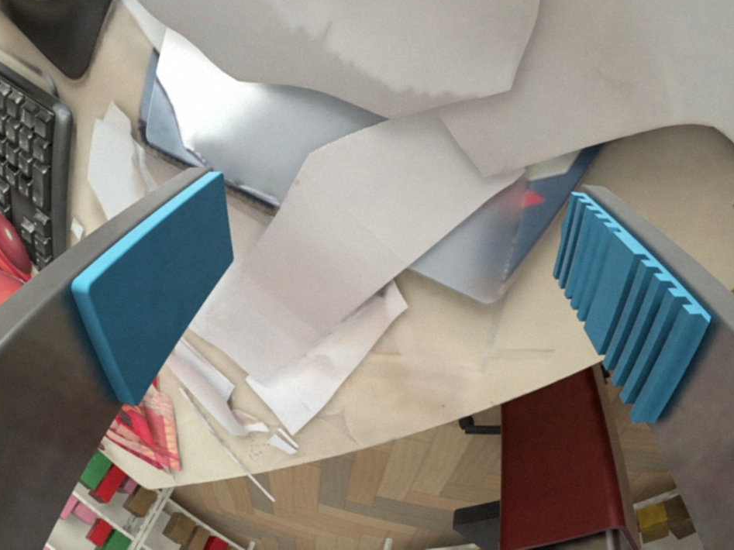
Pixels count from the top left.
claw tip to the white paper offcut at (354,179) distance - 10.0 cm
distance from fingertips to the spot at pixel (391,42) - 9.0 cm
the spot at pixel (325,96) ahead of fingertips along the approach axis - 9.9 cm
measured fingertip distance to the spot at pixel (725,14) - 15.9 cm
sideways alignment to the spot at pixel (325,96) - left: 3.1 cm
